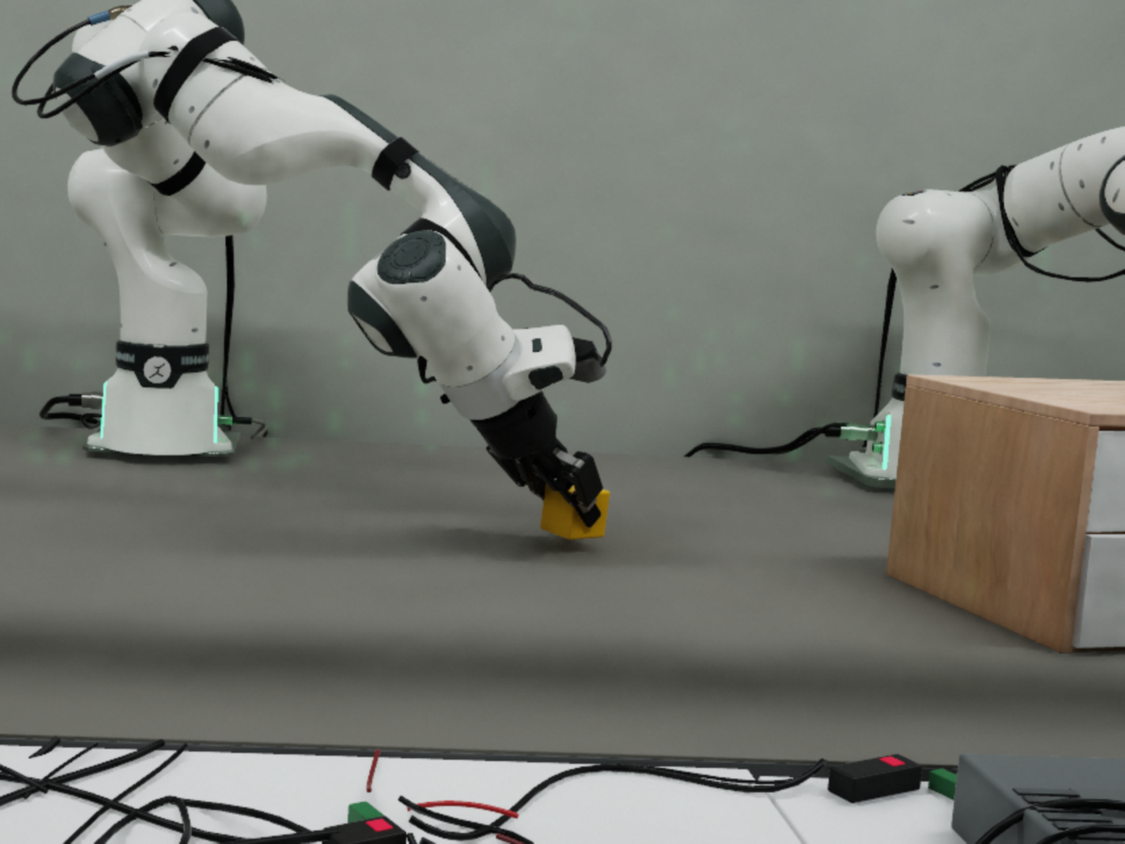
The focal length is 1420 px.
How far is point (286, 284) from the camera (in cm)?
206.7
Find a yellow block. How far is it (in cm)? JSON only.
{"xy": [552, 522], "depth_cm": 148.0}
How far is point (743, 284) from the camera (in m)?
2.109
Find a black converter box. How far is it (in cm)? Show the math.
Position in the image: (881, 775)
Opposite edges: (827, 787), (922, 769)
Apparent size = √((922 - 827)² + (787 - 769)²) = 97 px
Actual size ≈ 6.4 cm
Distance from the camera = focal length × actual size / apparent size = 1420 × 6.4 / 97 = 93.7 cm
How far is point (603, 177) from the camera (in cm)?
207.4
